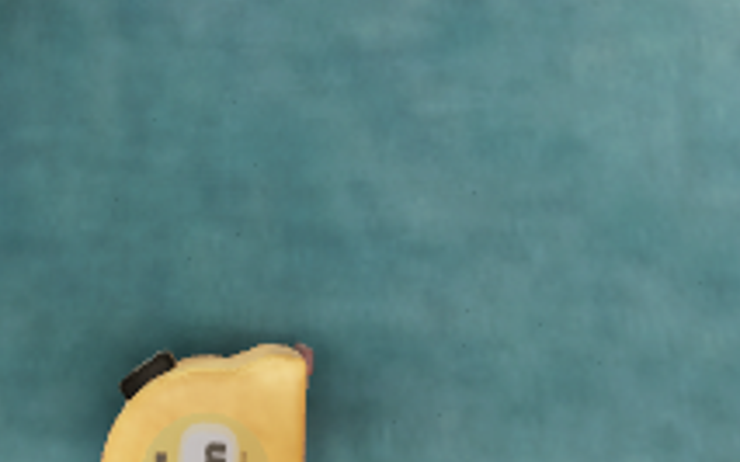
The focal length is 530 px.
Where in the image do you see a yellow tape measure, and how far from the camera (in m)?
(244, 429), 0.150 m

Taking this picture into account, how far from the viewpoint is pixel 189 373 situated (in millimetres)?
147

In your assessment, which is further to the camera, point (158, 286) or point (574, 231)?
point (574, 231)

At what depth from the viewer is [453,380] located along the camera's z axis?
206 mm

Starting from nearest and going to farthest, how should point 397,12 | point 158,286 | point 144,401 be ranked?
point 144,401 < point 158,286 < point 397,12

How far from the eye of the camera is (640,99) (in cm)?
23.9

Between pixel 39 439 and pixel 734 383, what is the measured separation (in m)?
0.24

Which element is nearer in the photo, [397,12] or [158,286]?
[158,286]

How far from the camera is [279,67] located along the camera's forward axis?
198 mm

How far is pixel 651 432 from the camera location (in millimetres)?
226

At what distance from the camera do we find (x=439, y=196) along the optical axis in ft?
0.69

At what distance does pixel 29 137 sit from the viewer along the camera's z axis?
16.6 cm

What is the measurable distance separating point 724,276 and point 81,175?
0.23m

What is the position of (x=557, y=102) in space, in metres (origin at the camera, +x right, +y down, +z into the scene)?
(0.061, -0.050, 0.229)

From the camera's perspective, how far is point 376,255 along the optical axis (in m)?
0.20

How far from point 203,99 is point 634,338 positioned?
0.17m

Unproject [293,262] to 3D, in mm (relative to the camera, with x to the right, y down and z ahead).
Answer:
(-33, 10, 193)

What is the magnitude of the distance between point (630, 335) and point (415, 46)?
0.13 metres
